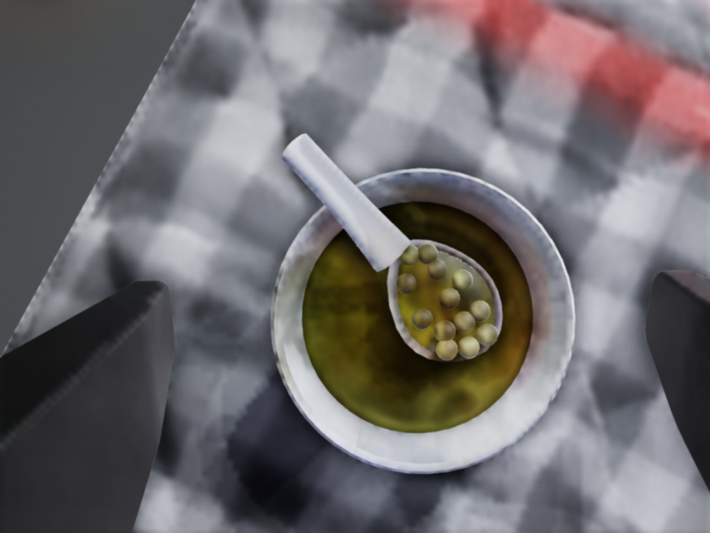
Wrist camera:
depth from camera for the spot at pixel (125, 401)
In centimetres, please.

~9.1 centimeters

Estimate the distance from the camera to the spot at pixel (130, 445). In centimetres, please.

~9.3 centimeters

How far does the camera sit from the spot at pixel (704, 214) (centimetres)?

~13.2 centimeters

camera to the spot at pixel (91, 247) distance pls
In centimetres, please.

~13.1 centimeters

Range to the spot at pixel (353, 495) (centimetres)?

~13.2 centimeters

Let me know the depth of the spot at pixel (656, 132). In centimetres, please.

~13.2 centimeters

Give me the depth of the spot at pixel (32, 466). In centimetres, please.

~7.0 centimeters

